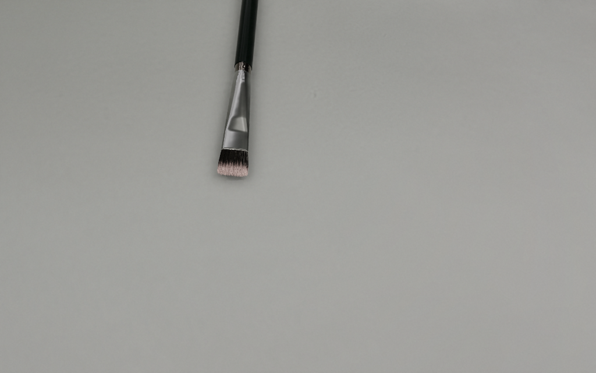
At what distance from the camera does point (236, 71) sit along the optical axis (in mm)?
132

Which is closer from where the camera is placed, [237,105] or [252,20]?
[237,105]

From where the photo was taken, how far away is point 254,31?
0.144 m

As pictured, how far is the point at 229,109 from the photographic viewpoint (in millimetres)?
125

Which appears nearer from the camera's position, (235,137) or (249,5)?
(235,137)

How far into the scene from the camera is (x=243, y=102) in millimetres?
126

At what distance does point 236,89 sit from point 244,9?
0.045m

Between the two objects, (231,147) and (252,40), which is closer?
(231,147)

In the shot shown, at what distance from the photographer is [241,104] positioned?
12.5cm

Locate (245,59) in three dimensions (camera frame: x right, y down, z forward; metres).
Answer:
(-0.021, -0.050, 0.134)

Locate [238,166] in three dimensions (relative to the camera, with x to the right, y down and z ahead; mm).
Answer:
(-20, -7, 115)

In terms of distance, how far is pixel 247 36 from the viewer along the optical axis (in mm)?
140

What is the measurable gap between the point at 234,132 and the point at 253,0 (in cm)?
7.0

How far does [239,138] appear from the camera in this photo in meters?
0.120

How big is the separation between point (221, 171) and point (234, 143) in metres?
0.012

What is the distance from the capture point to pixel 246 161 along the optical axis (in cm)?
11.7
